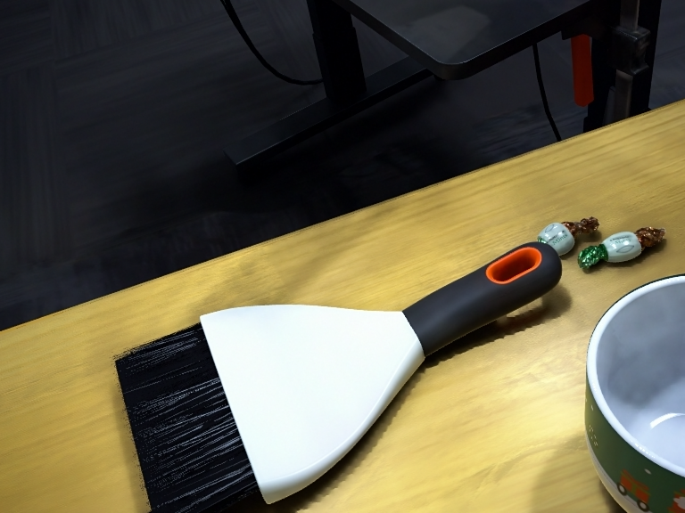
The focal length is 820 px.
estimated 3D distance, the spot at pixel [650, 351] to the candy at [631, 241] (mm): 111
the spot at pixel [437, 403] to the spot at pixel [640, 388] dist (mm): 116
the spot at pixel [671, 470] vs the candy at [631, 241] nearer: spot at pixel [671, 470]
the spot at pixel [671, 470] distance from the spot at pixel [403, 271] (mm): 261
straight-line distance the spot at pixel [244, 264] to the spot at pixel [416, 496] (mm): 229
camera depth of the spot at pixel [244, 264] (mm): 605
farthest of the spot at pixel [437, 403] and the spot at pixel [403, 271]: spot at pixel [403, 271]
